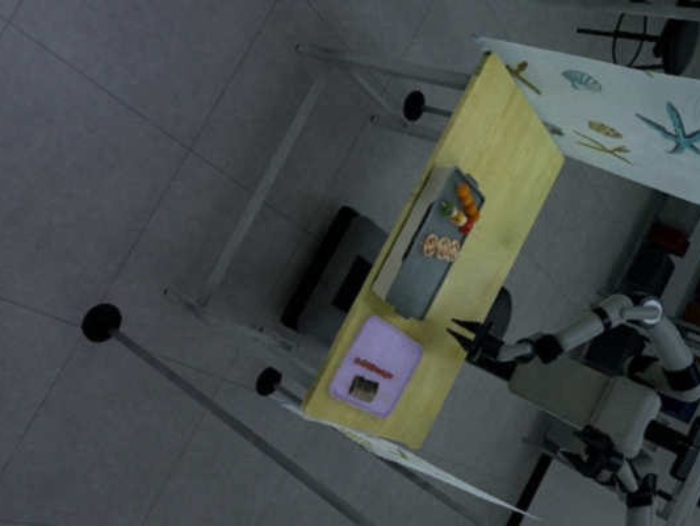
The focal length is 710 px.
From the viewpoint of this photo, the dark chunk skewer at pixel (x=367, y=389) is 1.82 m away.
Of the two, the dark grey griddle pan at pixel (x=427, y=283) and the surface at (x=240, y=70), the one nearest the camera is the dark grey griddle pan at pixel (x=427, y=283).
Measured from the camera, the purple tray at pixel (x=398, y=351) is 1.90 m away.
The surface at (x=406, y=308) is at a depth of 1.75 m.
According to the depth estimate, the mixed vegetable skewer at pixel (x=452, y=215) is 1.73 m from the camera.
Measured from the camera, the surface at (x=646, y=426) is 1.94 m away.
